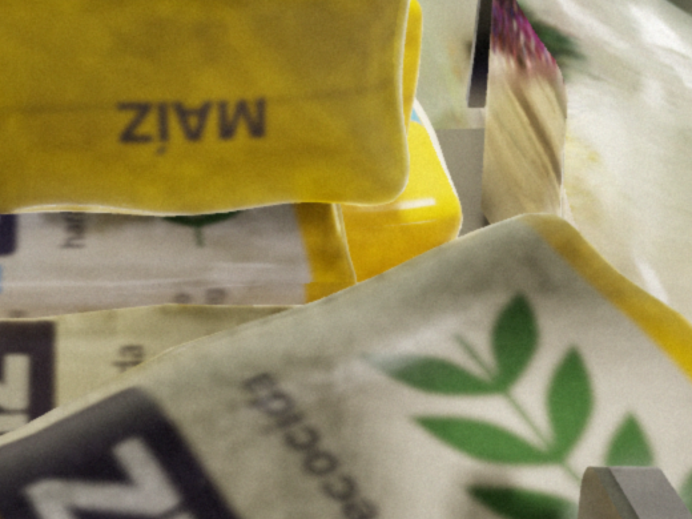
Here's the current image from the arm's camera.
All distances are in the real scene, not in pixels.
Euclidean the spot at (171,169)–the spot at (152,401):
132 millimeters
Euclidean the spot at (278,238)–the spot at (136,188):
36 millimeters
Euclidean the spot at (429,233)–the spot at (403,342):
251 millimeters
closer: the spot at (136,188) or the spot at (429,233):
the spot at (136,188)
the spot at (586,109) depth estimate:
466 millimeters
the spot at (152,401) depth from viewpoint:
200 millimeters
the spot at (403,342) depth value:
210 millimeters
